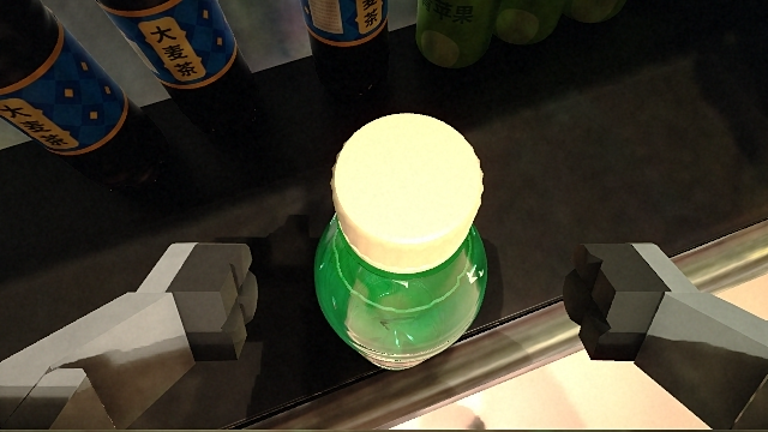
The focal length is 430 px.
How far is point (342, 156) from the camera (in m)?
0.09
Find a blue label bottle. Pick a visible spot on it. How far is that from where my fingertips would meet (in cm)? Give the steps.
Where the fingertips would meet: at (410, 264), depth ≈ 9.5 cm
Blue label bottle: at (34, 53), depth ≈ 21.9 cm
Forward = object depth - fingertip depth = 21.9 - 9.5 = 12.4 cm
Right of the fingertips ≈ -18.4 cm
Down from the fingertips ≈ -9.3 cm
Distance = sqrt(forward^2 + right^2 + down^2) = sqrt(12.4^2 + (-18.4)^2 + (-9.3)^2) = 24.1 cm
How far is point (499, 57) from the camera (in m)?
0.39
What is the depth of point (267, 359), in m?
0.30
